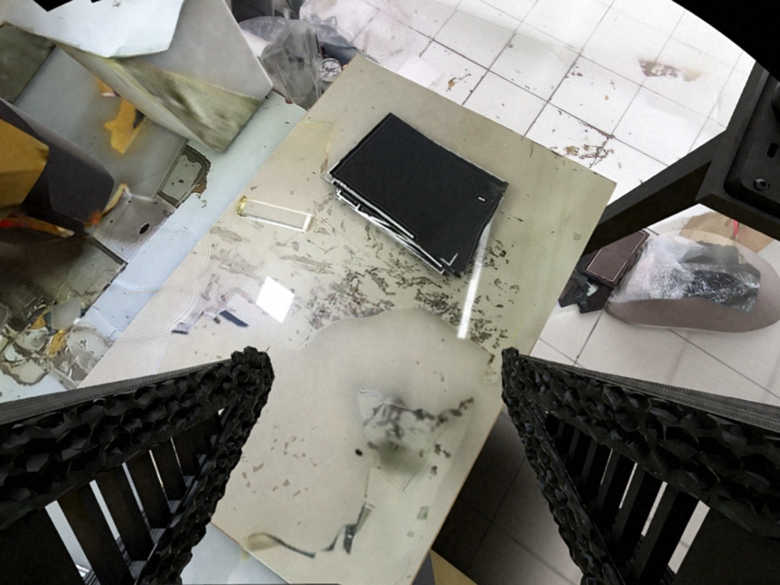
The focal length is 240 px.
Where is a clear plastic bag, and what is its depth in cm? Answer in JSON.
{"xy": [729, 279], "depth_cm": 74.2}
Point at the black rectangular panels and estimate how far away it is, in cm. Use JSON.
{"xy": [443, 181], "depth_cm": 19.6}
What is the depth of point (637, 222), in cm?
34.7
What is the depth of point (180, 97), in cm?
18.4
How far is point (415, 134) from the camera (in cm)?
20.3
